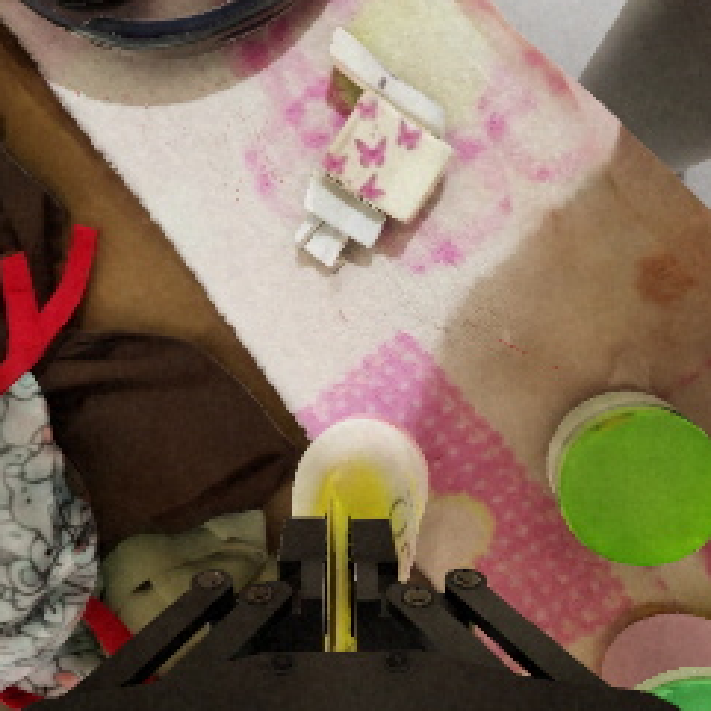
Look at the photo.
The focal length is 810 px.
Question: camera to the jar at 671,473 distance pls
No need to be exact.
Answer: roughly 0.32m

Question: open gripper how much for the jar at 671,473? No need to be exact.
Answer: roughly 0.07m

